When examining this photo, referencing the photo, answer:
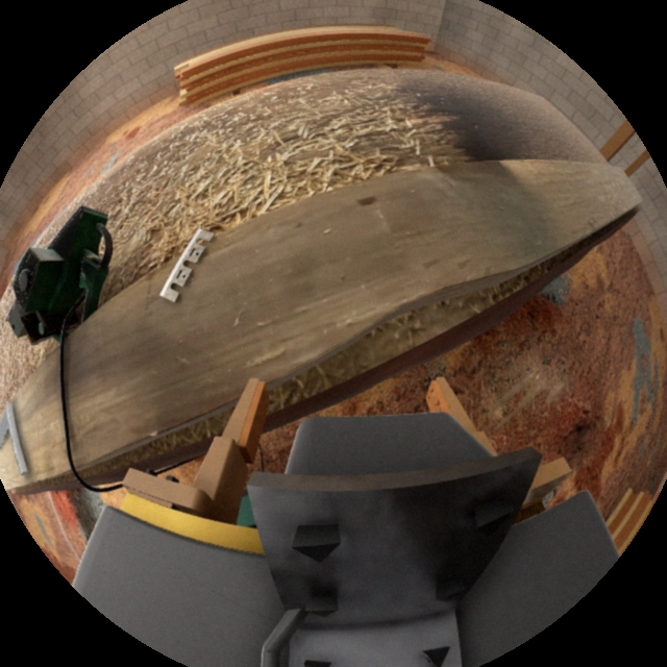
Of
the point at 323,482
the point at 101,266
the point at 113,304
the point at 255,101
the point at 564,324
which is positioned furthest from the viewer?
the point at 564,324

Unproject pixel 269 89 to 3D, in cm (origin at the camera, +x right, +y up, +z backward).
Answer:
(-16.6, 63.5, -41.4)

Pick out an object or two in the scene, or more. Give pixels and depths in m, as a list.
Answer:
- black power cord (62, 340): 0.200 m
- grey slotted planer blade (169, 294): 0.217 m
- electric hand planer (53, 291): 0.202 m
- wooden plank (372, 272): 0.224 m

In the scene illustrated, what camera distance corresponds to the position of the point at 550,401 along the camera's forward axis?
1008 millimetres

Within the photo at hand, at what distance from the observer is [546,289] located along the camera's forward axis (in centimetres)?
116.5

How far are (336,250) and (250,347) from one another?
0.390 feet

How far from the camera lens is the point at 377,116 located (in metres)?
0.376

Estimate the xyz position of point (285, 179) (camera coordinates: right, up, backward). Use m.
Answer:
(-0.073, 0.232, -0.325)

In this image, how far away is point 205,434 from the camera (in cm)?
25.3

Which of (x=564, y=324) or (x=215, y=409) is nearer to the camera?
(x=215, y=409)

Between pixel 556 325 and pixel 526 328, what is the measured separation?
0.291 meters

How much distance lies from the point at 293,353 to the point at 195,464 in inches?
46.90

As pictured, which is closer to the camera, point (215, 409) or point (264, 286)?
point (215, 409)

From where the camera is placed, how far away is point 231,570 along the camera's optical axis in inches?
1.15

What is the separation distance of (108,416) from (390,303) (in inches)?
12.94

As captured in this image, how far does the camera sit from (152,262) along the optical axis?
0.305m

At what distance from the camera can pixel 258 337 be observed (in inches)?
8.32

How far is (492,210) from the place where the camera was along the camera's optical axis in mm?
246
